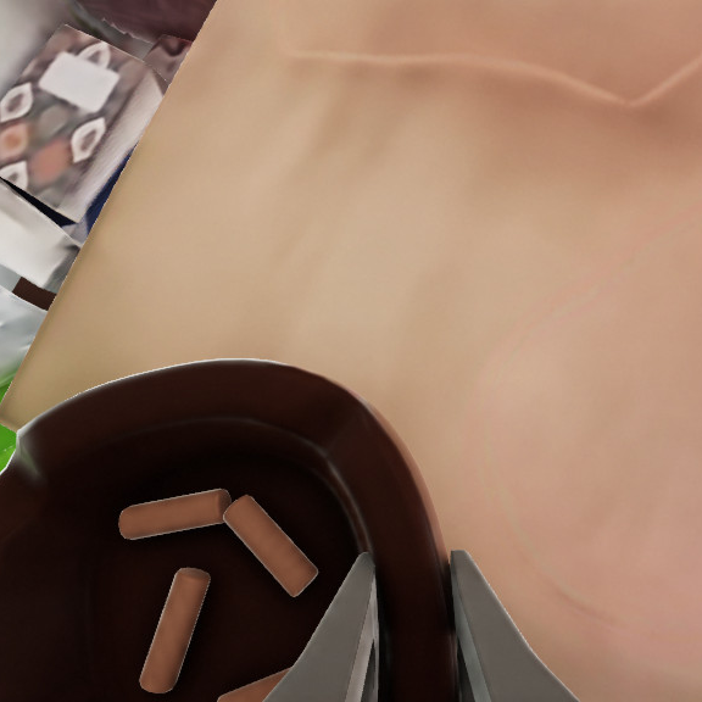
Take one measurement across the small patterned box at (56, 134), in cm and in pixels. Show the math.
Physical size ≈ 15.0 cm
Opposite edges: (18, 187), (119, 49)
Size in pixels = √((119 − 18)² + (187 − 49)²) = 171 px
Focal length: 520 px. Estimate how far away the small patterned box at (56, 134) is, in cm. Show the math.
Depth = focal length × physical size ÷ size in pixels = 520 × 15.0 ÷ 171 = 45.6 cm
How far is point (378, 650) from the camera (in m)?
0.100
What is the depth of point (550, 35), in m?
0.201
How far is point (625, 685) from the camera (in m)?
0.160
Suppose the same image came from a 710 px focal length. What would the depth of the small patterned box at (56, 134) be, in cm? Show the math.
Depth = focal length × physical size ÷ size in pixels = 710 × 15.0 ÷ 171 = 62.3 cm
